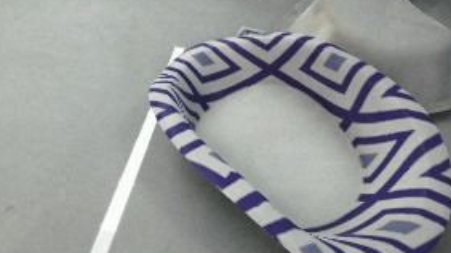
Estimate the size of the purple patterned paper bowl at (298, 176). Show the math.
Physical size ≈ 16.9 cm
Edge pixels: (204, 43), (433, 248)
Size in the image = √((433 − 204)² + (248 − 43)²) = 307 px
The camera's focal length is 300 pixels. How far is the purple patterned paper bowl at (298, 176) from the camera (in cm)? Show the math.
Distance = focal length × physical size ÷ size in the image = 300 × 16.9 ÷ 307 = 16.5 cm
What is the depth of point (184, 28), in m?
0.27
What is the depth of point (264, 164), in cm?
17.2
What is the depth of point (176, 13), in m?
0.29
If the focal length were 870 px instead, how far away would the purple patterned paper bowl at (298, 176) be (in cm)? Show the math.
Distance = focal length × physical size ÷ size in the image = 870 × 16.9 ÷ 307 = 47.9 cm
